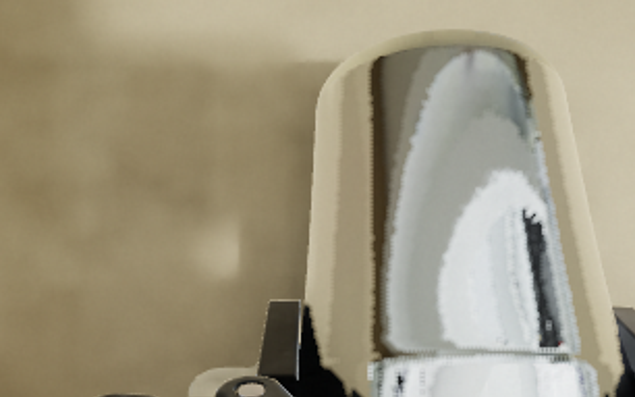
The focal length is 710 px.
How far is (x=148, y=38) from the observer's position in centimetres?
21.5

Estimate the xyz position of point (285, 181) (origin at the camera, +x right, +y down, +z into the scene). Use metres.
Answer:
(-0.009, -0.005, 0.200)

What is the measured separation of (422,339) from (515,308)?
0.017 m

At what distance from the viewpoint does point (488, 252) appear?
0.413 feet

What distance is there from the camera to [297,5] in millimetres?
220

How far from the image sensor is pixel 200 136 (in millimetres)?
204

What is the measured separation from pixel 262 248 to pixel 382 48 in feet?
0.228

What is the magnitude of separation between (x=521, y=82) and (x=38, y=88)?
14.1 cm

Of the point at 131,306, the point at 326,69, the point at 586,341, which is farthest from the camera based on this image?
the point at 326,69

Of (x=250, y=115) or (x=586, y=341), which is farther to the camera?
(x=250, y=115)

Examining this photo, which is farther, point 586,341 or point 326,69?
point 326,69

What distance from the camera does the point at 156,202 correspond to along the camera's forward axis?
197mm

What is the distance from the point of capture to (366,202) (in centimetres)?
13.7

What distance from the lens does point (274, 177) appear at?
20.0cm

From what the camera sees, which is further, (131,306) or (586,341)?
(131,306)

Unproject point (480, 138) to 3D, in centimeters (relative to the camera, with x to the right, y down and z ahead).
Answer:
(3.1, -1.2, 13.5)

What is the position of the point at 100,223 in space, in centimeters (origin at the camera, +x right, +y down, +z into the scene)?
(-6.0, 0.7, 19.4)

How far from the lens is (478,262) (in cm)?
12.5

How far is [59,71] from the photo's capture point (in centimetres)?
21.0

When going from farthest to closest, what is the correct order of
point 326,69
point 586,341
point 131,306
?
point 326,69 → point 131,306 → point 586,341

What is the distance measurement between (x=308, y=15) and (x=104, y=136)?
72 mm

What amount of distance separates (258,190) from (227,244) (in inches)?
0.69

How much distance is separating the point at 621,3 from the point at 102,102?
164mm
